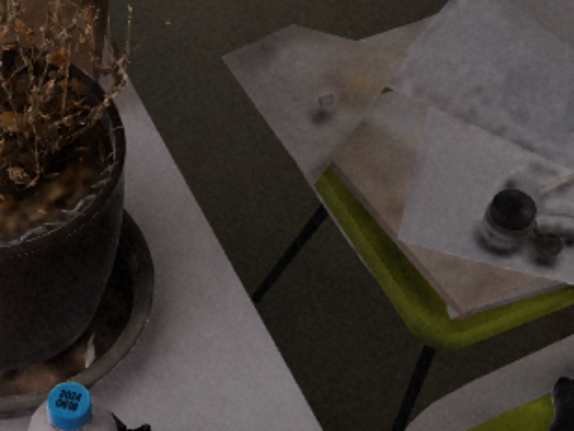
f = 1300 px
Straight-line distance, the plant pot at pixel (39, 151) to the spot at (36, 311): 13cm.
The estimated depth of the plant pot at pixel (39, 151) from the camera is 99cm.
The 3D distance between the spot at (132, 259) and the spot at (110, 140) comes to 15cm.
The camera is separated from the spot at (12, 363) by 110cm.
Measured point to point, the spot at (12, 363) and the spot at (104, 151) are 21cm apart.
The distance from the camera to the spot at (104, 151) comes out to 103cm.
